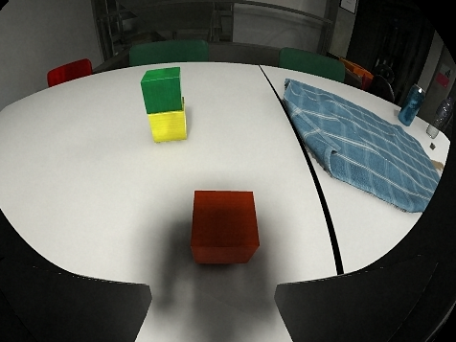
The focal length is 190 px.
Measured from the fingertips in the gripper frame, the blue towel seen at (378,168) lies 12.2 inches to the right, 2.3 inches up and 6.7 inches forward.
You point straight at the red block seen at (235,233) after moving 0.6 inches to the right and 0.7 inches up.
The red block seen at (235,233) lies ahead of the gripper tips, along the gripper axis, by 1.7 inches.
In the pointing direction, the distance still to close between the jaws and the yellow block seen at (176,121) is 7.3 inches.
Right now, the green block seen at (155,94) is 9.0 inches from the gripper tips.
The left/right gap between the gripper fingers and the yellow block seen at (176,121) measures 1.9 inches to the left.
